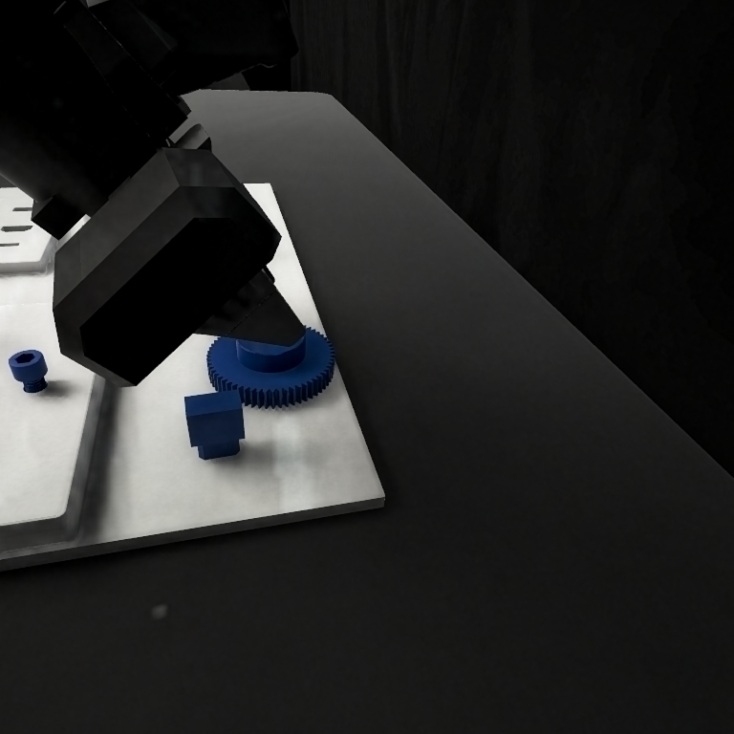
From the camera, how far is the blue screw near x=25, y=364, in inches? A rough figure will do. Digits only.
9
